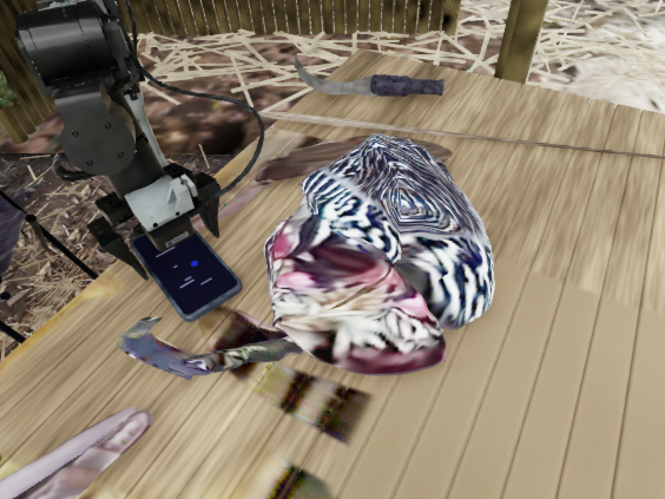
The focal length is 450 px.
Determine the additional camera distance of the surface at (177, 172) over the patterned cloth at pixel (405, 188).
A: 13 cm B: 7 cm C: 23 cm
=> B
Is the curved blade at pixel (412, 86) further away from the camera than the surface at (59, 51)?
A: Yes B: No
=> A
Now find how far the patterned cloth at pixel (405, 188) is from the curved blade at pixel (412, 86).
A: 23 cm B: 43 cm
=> B
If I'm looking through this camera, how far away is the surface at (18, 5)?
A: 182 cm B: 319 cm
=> A
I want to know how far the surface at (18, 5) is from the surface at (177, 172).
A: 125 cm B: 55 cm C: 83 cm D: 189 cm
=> D
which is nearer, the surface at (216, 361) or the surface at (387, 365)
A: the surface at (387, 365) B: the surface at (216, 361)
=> B
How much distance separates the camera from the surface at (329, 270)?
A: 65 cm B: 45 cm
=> B
